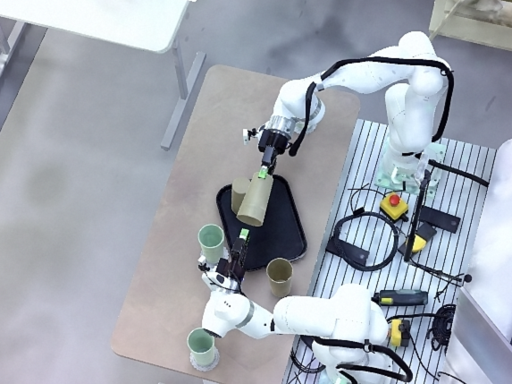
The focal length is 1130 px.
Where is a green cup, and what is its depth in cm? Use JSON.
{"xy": [214, 251], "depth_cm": 383.1}
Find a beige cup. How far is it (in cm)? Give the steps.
Location: (257, 209)
Endpoints: (248, 224), (260, 178)
Span in the image = sqrt((260 - 248)**2 + (224 - 178)**2) = 48 px
True span ~ 15.8 cm
Distance from the camera = focal length * true span / span in the image = 1130 * 15.8 / 48 = 372.0 cm
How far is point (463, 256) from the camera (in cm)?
406.2
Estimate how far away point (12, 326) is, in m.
4.83
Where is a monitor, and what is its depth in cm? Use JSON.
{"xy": [494, 344], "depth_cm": 347.4}
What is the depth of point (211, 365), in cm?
376.7
